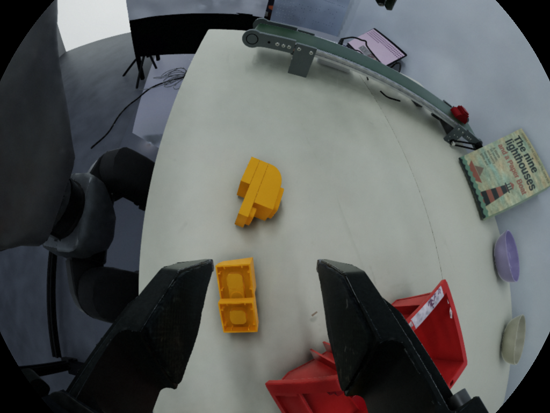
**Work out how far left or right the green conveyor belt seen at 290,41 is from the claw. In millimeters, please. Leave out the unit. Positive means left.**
-32

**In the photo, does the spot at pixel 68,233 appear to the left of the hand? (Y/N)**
Y.

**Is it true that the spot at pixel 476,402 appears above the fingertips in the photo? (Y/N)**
N.

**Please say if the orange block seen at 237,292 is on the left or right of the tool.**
left

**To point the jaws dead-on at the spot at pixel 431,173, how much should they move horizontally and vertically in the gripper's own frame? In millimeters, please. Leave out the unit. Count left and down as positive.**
-307, -19

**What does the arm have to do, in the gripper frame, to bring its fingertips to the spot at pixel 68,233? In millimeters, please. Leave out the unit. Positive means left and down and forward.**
284, 40, 93

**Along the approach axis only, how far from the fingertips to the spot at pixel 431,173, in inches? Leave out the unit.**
9.9

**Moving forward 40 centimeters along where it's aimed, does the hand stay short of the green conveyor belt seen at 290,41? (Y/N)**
N.

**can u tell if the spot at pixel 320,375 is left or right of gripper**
right

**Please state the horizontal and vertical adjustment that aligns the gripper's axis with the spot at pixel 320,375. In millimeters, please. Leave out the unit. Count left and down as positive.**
-40, 114

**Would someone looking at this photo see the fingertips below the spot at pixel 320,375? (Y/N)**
N.

